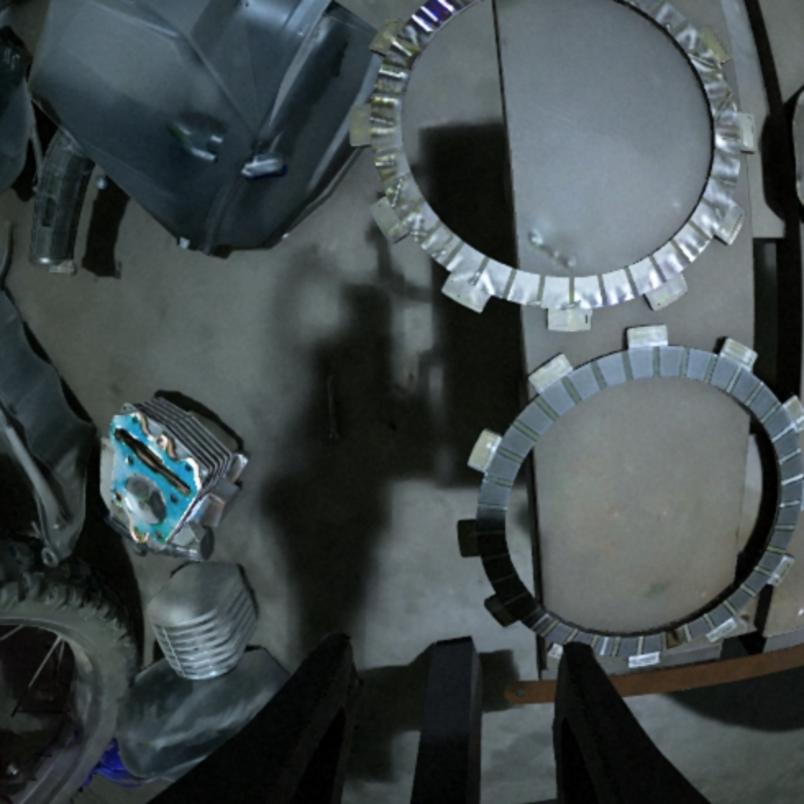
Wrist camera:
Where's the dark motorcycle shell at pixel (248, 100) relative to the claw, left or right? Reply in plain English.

The dark motorcycle shell at pixel (248, 100) is positioned to the gripper's left.

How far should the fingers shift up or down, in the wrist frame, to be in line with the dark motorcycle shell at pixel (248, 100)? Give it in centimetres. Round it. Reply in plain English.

For the arm to point straight at the dark motorcycle shell at pixel (248, 100), its up/down shift in the gripper's own frame is 13 cm up.

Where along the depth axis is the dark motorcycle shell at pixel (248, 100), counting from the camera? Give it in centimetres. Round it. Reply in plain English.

The range from the camera to the dark motorcycle shell at pixel (248, 100) is 30 cm.

